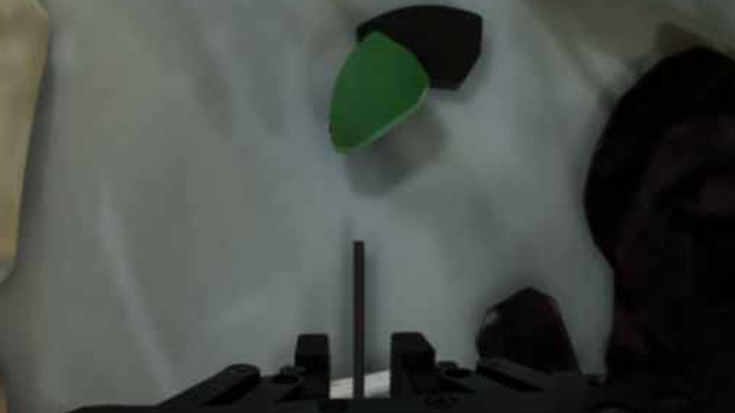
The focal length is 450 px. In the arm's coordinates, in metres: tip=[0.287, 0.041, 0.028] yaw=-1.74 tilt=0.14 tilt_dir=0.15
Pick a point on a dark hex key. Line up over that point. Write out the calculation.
Dark hex key: pixel (358, 335)
Spot straight below the gripper: (354, 332)
Offset right in the picture: about 0.001 m
Offset up in the picture: about -0.002 m
Picture right, in the arm's axes = (cos(yaw), sin(yaw)) = (cos(-1.74), sin(-1.74)) = (-0.168, -0.986)
Picture up, in the arm's axes = (-sin(yaw), cos(yaw)) = (0.986, -0.168)
Move = offset right * picture right + offset up * picture up = 0.001 * (-0.168, -0.986) + (-0.002) * (0.986, -0.168) = (-0.002, -0.001) m
Goal = tip + move = (0.287, 0.041) + (-0.002, -0.001) = (0.285, 0.040) m
Length of the move = sqrt((-0.002)^2 + (-0.001)^2) = 0.002 m
Lined up already (within 0.02 m)? 0.002 < 0.02, so yes
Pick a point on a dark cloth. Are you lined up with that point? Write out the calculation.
Dark cloth: pixel (692, 238)
Spot straight below the gripper: (354, 332)
Offset right in the picture: about 0.144 m
Offset up in the picture: about 0.028 m
Picture right, in the arm's axes = (cos(yaw), sin(yaw)) = (cos(-1.74), sin(-1.74)) = (-0.168, -0.986)
Picture up, in the arm's axes = (-sin(yaw), cos(yaw)) = (0.986, -0.168)
Move = offset right * picture right + offset up * picture up = 0.144 * (-0.168, -0.986) + 0.028 * (0.986, -0.168) = (0.003, -0.147) m
Goal = tip + move = (0.287, 0.041) + (0.003, -0.147) = (0.290, -0.106) m
Length of the move = sqrt(0.003^2 + (-0.147)^2) = 0.147 m
Lined up (within 0.02 m)? 0.147 >= 0.02, so no
